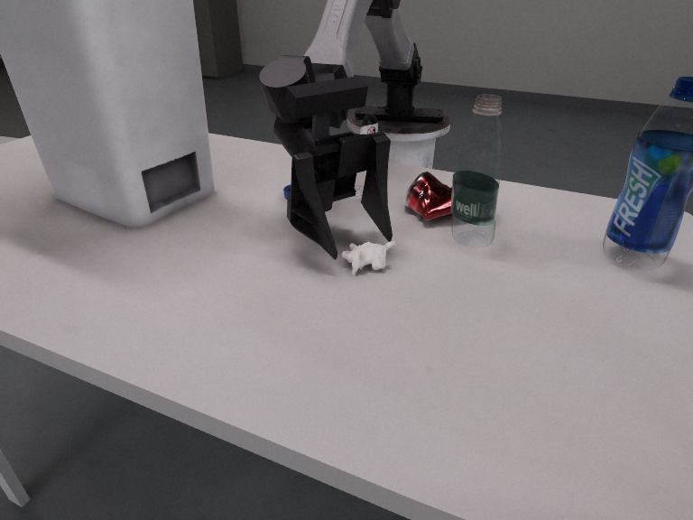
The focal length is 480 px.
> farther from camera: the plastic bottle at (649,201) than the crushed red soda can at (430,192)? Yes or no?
No.
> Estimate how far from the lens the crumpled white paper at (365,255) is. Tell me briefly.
The estimated depth of the crumpled white paper at (365,255) from the camera is 560mm.
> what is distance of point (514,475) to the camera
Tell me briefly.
The depth of point (514,475) is 341mm.
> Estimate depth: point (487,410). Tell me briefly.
The distance from the camera to point (487,410) is 390mm.
